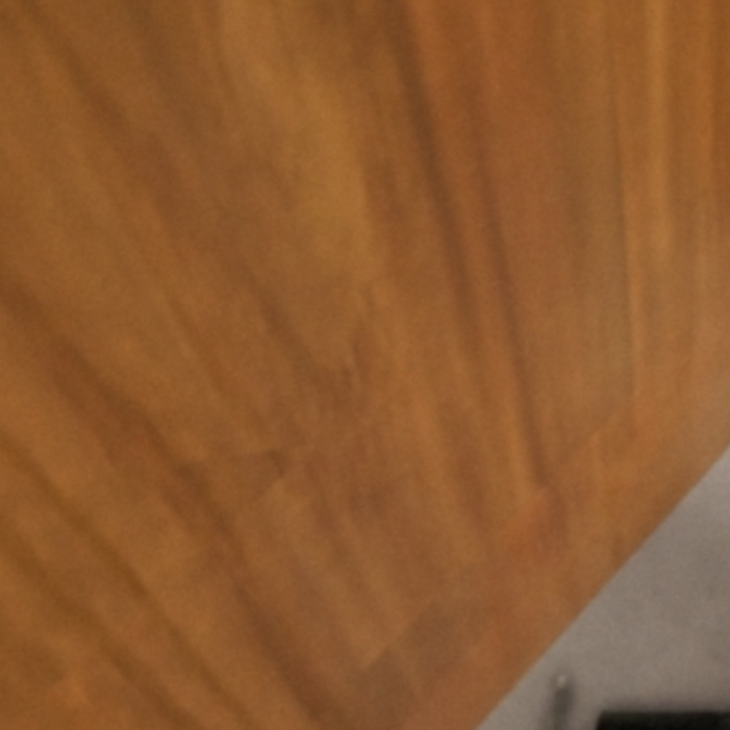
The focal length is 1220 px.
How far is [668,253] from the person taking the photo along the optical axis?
0.196m

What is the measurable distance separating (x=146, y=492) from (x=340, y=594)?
51 mm

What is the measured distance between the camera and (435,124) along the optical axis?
0.136m

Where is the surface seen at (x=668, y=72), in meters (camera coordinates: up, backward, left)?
(0.041, -0.166, -0.043)

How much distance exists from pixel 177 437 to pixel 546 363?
7.1 centimetres

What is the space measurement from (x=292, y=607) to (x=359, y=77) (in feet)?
0.258

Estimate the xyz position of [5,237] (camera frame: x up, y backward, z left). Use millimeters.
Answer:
(11, -105, 30)

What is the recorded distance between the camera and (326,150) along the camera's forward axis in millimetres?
126

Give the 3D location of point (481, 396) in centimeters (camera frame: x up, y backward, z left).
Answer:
(-0.5, -17.7, -1.7)

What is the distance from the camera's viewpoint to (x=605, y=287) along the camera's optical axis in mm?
187

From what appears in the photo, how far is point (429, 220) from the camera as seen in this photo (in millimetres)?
145

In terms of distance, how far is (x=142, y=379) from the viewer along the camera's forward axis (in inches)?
4.95

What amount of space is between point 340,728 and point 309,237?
10.1 centimetres

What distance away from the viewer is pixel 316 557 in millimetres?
168

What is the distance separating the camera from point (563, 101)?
0.498ft

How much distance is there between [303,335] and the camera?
0.140 m
